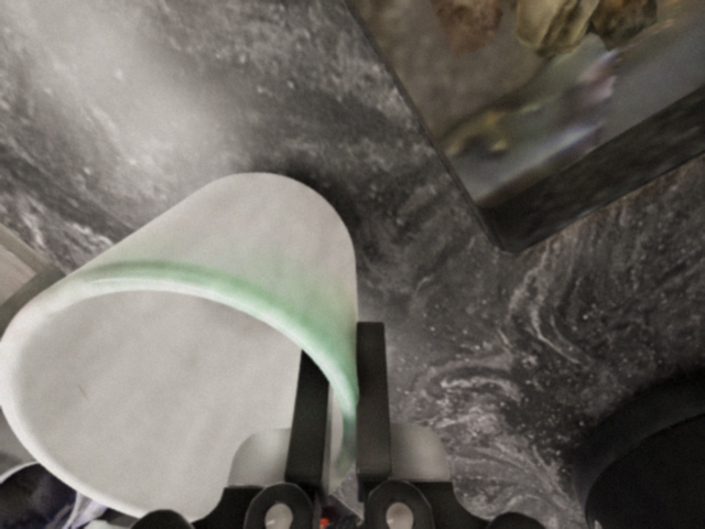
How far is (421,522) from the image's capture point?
0.211 ft

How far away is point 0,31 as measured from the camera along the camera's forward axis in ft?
0.457

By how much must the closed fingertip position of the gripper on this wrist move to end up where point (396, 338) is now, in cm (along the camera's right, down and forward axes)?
(2.5, 1.7, 9.5)

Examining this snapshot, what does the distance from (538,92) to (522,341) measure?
0.288 meters

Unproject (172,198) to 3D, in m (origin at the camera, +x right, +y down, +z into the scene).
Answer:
(-0.079, -0.029, 0.168)

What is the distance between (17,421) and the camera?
0.085m

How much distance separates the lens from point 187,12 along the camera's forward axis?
0.134 m

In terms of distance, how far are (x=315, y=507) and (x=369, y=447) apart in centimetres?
1.5

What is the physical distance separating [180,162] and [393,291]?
0.366ft

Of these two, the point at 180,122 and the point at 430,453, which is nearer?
the point at 430,453

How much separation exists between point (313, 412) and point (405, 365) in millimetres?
136

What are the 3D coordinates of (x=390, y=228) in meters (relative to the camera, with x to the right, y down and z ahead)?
(0.017, -0.016, 0.171)

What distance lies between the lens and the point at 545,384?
0.696ft

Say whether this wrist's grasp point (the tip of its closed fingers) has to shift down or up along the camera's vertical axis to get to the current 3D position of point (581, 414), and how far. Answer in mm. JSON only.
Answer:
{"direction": "down", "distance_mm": 66}

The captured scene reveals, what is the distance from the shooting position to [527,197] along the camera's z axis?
0.208 metres

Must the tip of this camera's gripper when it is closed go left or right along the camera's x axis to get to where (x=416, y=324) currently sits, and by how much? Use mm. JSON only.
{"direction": "right", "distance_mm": 35}

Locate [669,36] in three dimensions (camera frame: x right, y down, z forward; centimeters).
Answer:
(24.2, -17.4, 29.1)

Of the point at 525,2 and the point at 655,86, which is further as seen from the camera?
the point at 525,2

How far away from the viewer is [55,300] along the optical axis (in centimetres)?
7.0

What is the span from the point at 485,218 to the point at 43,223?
0.217 m

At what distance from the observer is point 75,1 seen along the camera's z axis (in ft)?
0.439

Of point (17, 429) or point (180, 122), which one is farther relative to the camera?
point (180, 122)

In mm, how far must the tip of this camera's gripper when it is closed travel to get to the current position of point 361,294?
83

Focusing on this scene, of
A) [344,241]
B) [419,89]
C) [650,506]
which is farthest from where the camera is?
[419,89]

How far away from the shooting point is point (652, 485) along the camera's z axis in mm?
187

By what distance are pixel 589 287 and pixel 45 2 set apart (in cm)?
24.9

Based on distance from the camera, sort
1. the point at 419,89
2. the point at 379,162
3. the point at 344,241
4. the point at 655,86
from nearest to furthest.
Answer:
the point at 344,241 → the point at 379,162 → the point at 655,86 → the point at 419,89
